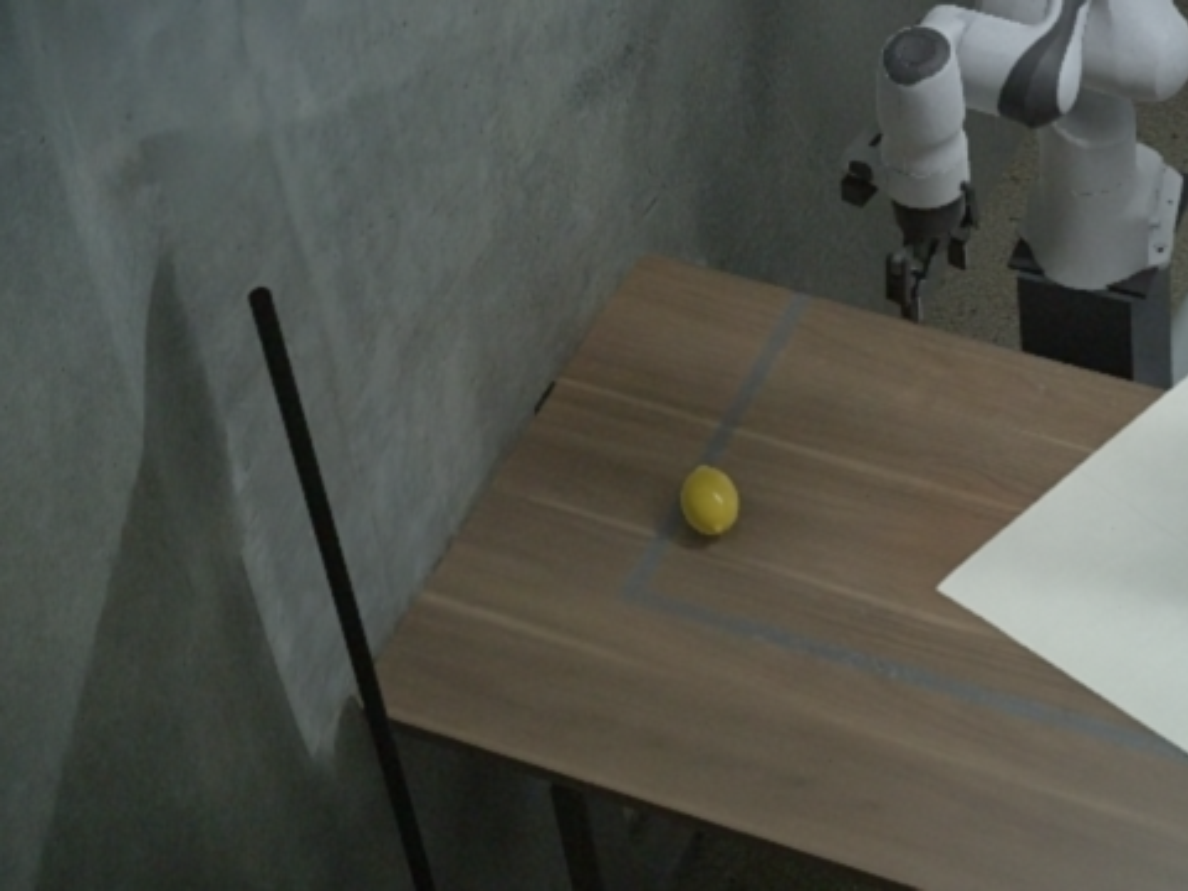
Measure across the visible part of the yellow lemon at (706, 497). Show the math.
Real size ≈ 6.9 cm
Edges: (688, 479), (732, 523)
Size in pixels = sqrt((732 - 688)^2 + (523 - 479)^2) = 62 px
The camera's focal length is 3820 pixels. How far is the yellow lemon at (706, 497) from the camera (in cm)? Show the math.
Distance = focal length * real size / size in pixels = 3820 * 6.9 / 62 = 425.1 cm
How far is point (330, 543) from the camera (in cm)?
373.2
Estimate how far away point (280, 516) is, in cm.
389.7
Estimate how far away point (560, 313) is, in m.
4.410
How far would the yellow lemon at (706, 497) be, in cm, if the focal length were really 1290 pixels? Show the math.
Distance = focal length * real size / size in pixels = 1290 * 6.9 / 62 = 143.6 cm
